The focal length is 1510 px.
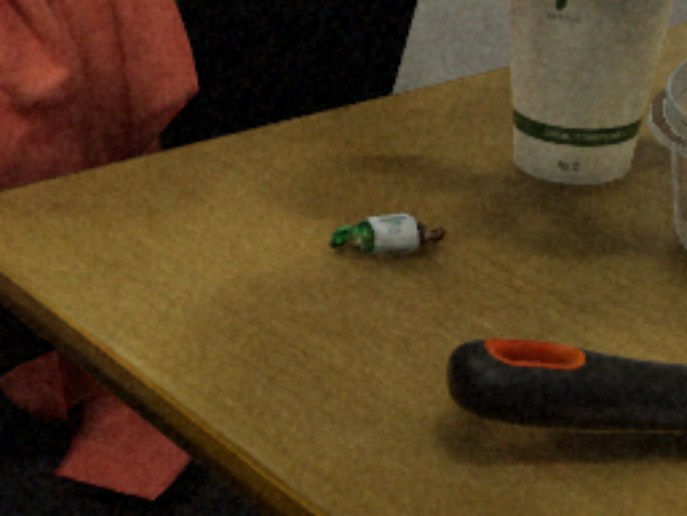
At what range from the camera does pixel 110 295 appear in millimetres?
661

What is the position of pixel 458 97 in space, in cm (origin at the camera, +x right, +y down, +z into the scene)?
(6.7, -9.4, 91.2)

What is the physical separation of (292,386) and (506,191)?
0.231 meters

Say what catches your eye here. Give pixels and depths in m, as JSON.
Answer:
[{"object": "white paper cup", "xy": [608, 54], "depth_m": 0.755}]

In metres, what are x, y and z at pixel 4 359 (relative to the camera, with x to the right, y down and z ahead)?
(-0.251, 0.075, 1.099)

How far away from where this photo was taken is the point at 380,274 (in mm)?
690

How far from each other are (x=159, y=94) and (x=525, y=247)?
0.375m

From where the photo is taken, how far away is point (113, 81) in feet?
3.240

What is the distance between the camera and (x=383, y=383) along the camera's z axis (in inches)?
23.58

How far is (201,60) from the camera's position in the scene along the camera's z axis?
3.639 feet

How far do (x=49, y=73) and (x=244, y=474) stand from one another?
0.476 metres

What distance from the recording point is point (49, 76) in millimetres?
954

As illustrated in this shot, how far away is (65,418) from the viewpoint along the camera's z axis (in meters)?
1.043

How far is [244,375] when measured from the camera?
0.600 m
